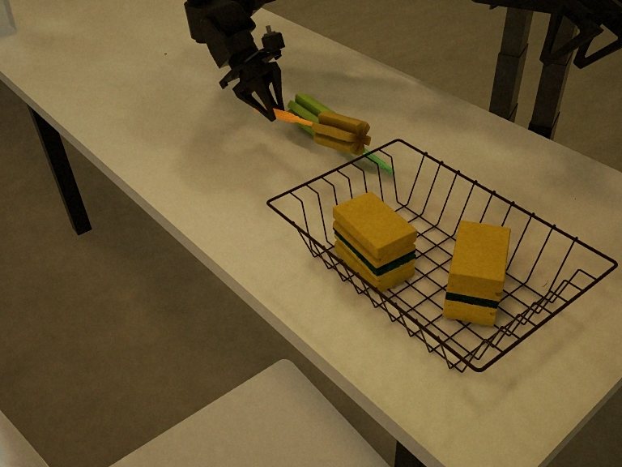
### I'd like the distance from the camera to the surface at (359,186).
40.0 in

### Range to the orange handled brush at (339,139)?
38.2 in

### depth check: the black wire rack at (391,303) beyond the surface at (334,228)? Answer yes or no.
no

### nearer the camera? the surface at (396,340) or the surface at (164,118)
the surface at (396,340)

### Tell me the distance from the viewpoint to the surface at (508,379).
28.6 in

